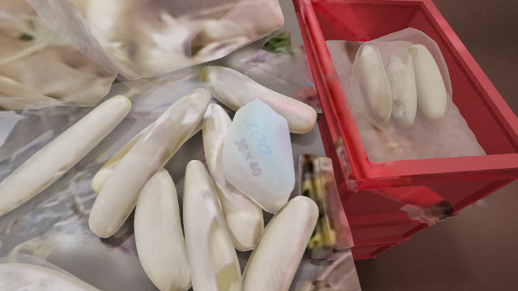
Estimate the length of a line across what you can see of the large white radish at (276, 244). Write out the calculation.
Actual span ≈ 6.7 cm
Edge pixels: (260, 237), (302, 255)
Span in pixels = √((302 - 260)² + (255 - 237)²) = 46 px
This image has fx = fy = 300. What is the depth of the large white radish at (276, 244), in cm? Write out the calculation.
Distance from the camera = focal length · actual span / span in pixels = 300 · 6.7 / 46 = 43.7 cm
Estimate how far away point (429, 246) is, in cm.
135.7
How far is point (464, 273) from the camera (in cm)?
130.8
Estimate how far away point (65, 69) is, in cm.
46.8
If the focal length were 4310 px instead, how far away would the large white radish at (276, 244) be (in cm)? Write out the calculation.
Distance from the camera = focal length · actual span / span in pixels = 4310 · 6.7 / 46 = 627.8 cm
